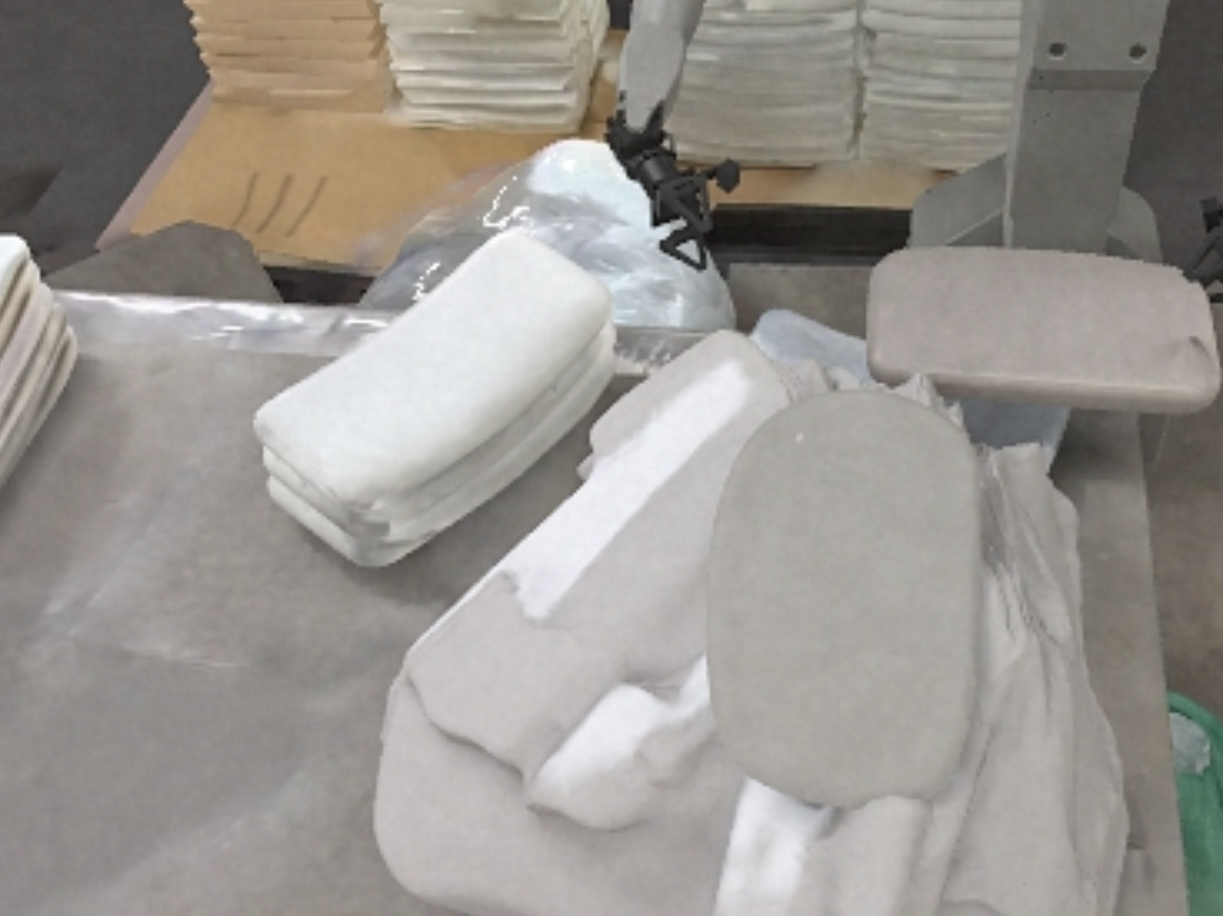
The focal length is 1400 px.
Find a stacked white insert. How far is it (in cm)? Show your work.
Position in the image: (441, 388)
Edges: (302, 476), (584, 270)
Apparent size = √((584 − 302)² + (476 − 270)²) = 349 px
True size ≈ 45.3 cm
Distance = focal length × true size ÷ apparent size = 1400 × 45.3 ÷ 349 = 181.7 cm
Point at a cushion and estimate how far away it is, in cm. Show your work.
Position in the image: (1014, 348)
Edges: (866, 314), (1216, 340)
Apparent size = √((1216 − 866)² + (340 − 314)²) = 351 px
True size ≈ 44.0 cm
Distance = focal length × true size ÷ apparent size = 1400 × 44.0 ÷ 351 = 175.5 cm
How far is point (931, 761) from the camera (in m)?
1.179
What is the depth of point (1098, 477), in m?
1.842
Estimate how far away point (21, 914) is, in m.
1.444
